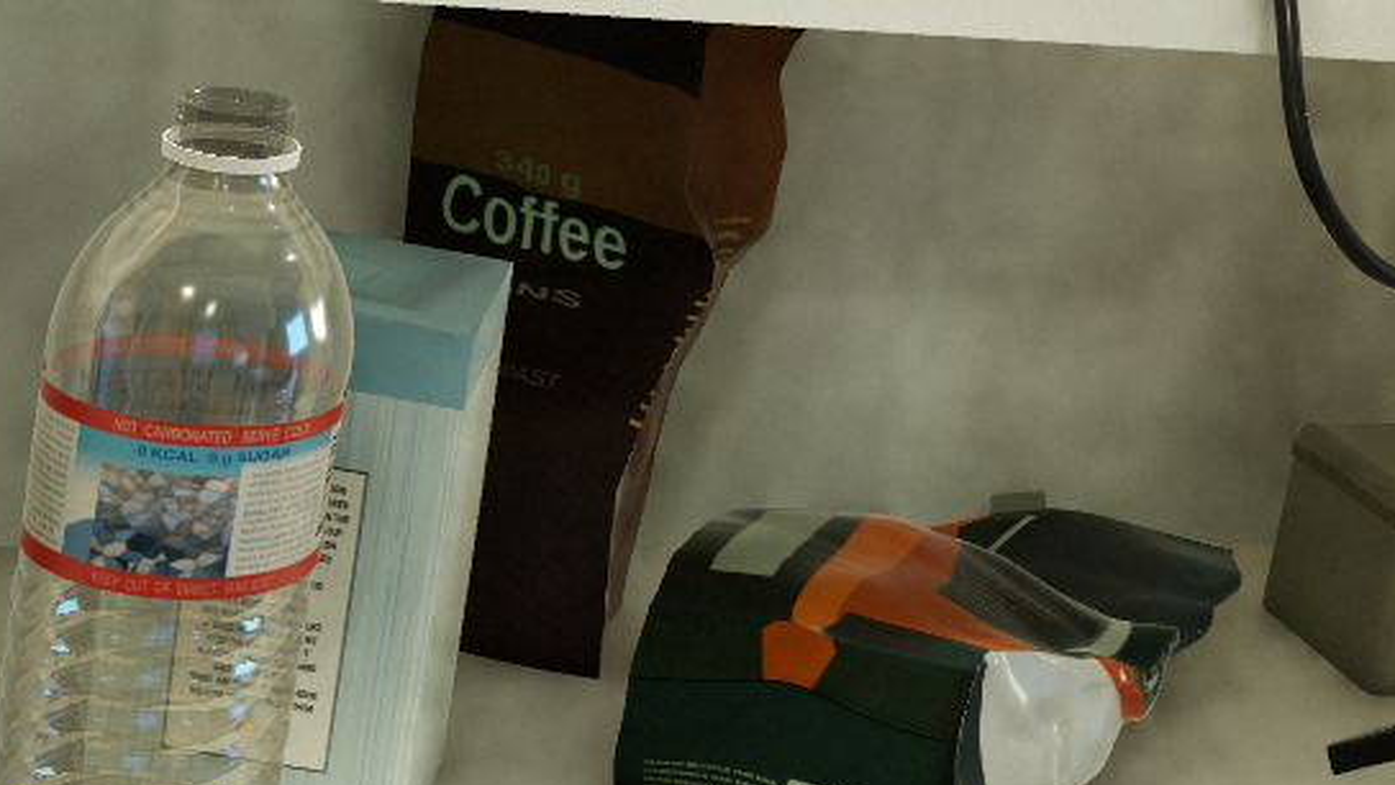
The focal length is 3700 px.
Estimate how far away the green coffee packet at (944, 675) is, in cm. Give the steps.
Physical span ≈ 12.4 cm
Edge pixels: (649, 602), (1126, 720)
Span in pixels = sqrt((1126 - 649)^2 + (720 - 602)^2) = 491 px
Distance = focal length * physical span / span in pixels = 3700 * 12.4 / 491 = 93.4 cm
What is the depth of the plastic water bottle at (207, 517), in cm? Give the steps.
Physical span ≈ 6.2 cm
Edge pixels: (26, 492), (322, 533)
Span in pixels = sqrt((322 - 26)^2 + (533 - 492)^2) = 299 px
Distance = focal length * physical span / span in pixels = 3700 * 6.2 / 299 = 76.7 cm
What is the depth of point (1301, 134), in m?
0.802
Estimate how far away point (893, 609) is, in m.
0.910
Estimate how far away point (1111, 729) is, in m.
0.927
